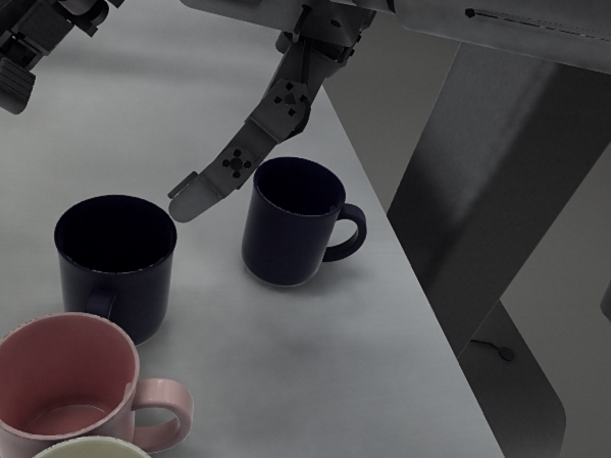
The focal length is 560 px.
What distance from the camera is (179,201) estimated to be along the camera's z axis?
0.27 meters

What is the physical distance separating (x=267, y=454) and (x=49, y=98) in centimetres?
47.8

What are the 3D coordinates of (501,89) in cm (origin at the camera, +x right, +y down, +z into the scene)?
(18.7, -13.3, 53.6)

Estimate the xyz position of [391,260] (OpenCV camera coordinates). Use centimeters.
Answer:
(8.9, 3.3, 58.1)

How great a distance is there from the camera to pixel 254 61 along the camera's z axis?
82.9 cm

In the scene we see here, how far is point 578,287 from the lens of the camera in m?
1.81

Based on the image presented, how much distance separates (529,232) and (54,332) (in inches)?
20.32

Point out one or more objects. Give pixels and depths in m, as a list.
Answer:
- dark blue mug (132, 283): 0.378 m
- pink mug (45, 365): 0.359 m

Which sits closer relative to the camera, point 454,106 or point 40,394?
point 40,394

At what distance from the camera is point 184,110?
694mm

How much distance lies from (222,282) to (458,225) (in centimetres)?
26.9

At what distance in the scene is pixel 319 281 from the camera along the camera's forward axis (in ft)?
1.76

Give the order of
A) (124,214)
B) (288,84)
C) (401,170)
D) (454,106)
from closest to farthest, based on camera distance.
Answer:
(288,84), (124,214), (454,106), (401,170)

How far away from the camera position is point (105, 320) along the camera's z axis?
34.1cm

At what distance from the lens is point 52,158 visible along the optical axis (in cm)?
57.7

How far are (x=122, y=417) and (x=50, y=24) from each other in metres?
0.22

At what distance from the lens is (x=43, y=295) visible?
456mm

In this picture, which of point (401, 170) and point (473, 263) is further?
point (401, 170)
